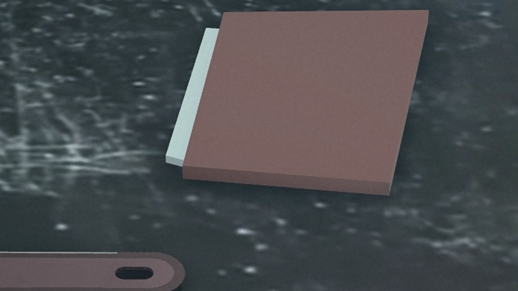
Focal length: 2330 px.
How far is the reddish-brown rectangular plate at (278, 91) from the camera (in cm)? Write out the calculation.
Actual size ≈ 5.3 cm
Opposite edges: (188, 84), (409, 103)
Size in the image = √((409 − 188)² + (103 − 84)²) = 222 px
Depth = focal length × actual size ÷ size in the image = 2330 × 5.3 ÷ 222 = 55.6 cm
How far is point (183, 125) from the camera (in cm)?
54.7
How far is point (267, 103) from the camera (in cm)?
55.3
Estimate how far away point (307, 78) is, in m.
0.562
